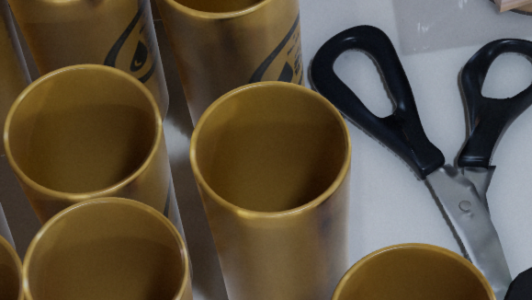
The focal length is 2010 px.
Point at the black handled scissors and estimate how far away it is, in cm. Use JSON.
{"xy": [467, 202], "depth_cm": 94.8}
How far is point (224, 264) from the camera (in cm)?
86.8
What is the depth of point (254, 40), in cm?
87.4
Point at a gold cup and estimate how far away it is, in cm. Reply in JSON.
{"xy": [286, 221], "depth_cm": 80.4}
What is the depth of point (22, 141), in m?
0.846
